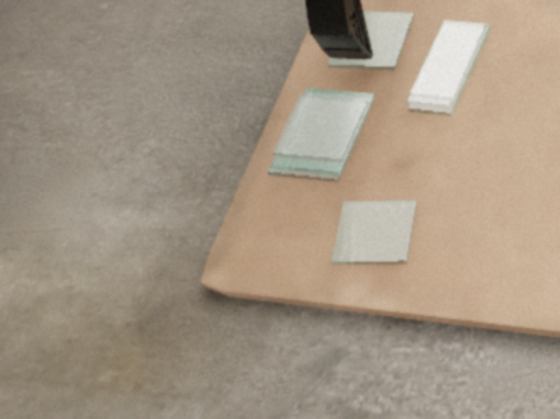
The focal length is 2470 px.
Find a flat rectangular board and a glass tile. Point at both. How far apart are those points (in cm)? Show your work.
Flat rectangular board: pixel (544, 168), depth ≈ 146.6 cm
Glass tile: pixel (380, 229), depth ≈ 144.2 cm
Offset in the image plane ≈ 10.3 cm
Depth offset = 146.6 − 144.2 = 2.4 cm
Straight-line distance = √(offset in the image plane² + depth offset²) = √(10.3² + 2.4²) = 10.6 cm
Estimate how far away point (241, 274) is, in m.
1.434
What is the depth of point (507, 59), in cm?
154.8
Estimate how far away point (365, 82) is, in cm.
155.1
